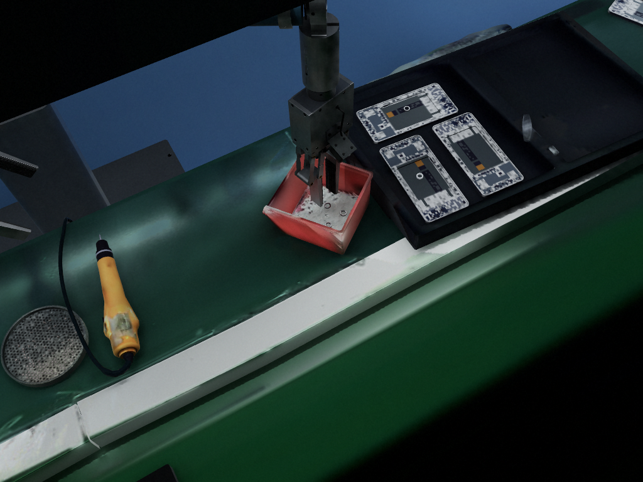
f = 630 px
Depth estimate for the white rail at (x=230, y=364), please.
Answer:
899 mm
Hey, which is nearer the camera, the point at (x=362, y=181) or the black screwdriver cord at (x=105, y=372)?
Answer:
the black screwdriver cord at (x=105, y=372)
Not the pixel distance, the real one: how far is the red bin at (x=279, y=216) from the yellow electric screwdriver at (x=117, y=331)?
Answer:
291 mm
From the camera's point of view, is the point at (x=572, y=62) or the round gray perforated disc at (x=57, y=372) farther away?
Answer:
the point at (x=572, y=62)
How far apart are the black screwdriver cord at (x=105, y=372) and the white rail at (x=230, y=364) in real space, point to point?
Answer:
171 mm
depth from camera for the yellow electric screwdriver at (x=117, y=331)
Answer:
896 mm
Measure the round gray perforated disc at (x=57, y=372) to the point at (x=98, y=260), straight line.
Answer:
179 mm
